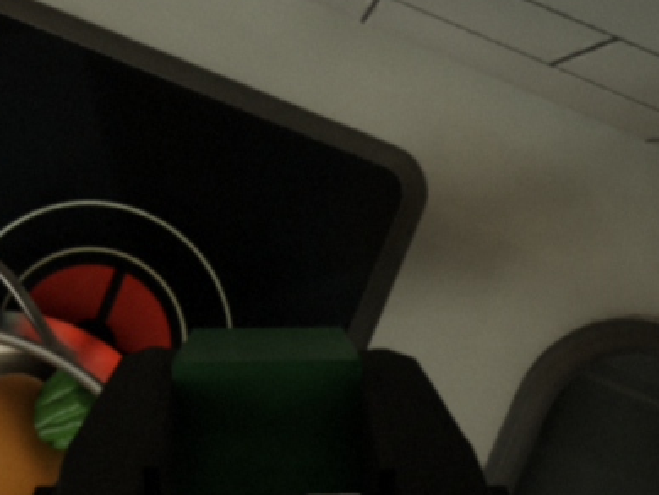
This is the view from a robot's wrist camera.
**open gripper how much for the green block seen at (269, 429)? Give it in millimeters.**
36 millimeters

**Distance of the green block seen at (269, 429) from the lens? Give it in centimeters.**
14.0 centimeters

